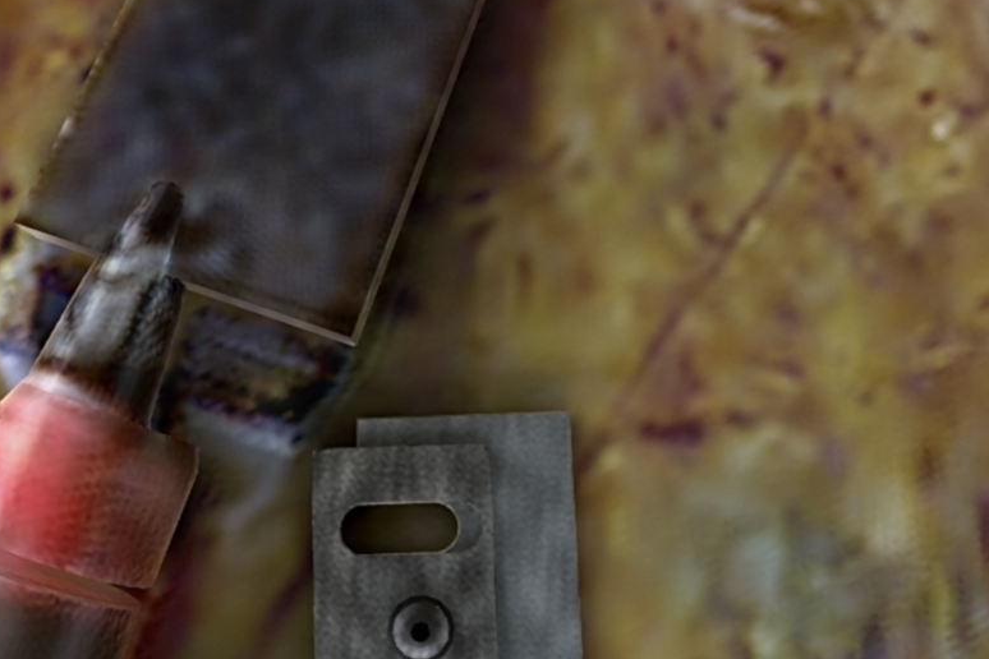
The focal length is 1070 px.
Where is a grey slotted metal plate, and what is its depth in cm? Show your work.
Position in the image: (392, 637)
Edge pixels: (313, 591), (578, 586)
Span in the image = √((578 - 313)² + (591 - 586)²) = 265 px
Real span ≈ 3.5 cm
Depth = focal length · real span / span in the image = 1070 · 3.5 / 265 = 14.1 cm
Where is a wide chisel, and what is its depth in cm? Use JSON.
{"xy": [244, 151], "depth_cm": 13.8}
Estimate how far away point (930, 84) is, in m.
0.154
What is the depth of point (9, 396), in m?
0.128
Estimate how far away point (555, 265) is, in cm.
15.1
